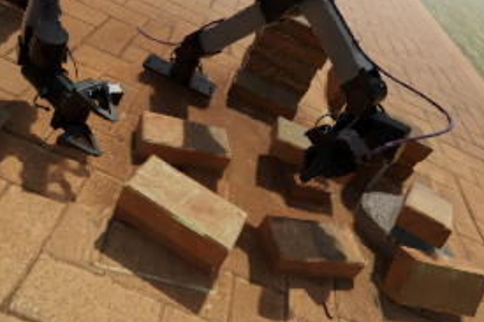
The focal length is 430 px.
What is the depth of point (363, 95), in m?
0.79
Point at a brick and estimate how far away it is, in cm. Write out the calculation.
Position in the image: (453, 280)
Edges: (431, 309), (443, 255)
Size in the image = sqrt((443 - 431)**2 + (309 - 255)**2) = 55 px
Real size ~ 10.6 cm
Distance from the camera = focal length * real size / size in the image = 430 * 10.6 / 55 = 82.9 cm
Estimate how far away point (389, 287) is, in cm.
84.8
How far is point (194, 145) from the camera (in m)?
0.91
